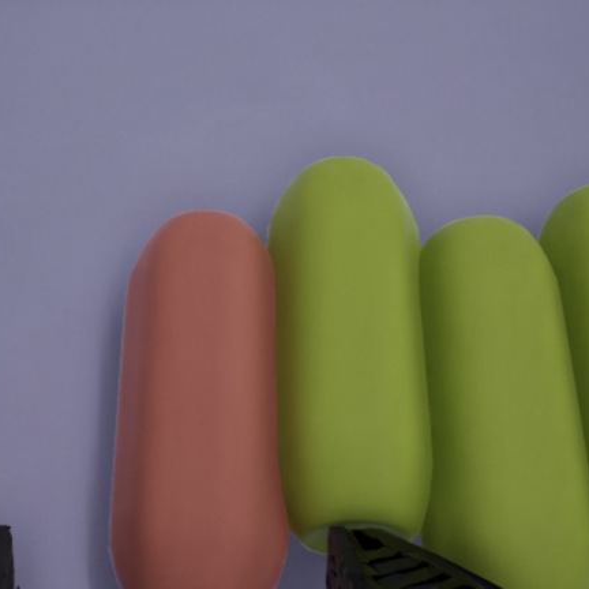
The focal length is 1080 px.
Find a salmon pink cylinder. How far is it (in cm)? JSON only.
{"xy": [228, 520], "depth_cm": 11.7}
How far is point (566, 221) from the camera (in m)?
0.143
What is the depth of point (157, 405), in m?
0.125
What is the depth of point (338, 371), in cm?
12.6
